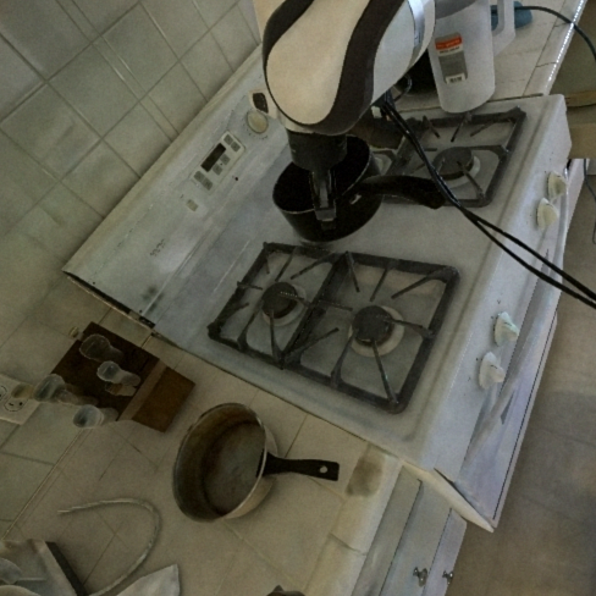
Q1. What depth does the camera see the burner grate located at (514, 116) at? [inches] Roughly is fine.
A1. That's 29 inches.

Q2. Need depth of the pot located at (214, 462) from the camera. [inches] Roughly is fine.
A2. About 25 inches.

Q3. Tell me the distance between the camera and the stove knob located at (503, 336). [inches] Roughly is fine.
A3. It's roughly 23 inches from the lens.

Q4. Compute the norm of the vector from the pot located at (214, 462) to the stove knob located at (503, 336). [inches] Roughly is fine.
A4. Roughly 20 inches.

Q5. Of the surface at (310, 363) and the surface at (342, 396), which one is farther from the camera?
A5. The surface at (310, 363), by depth.

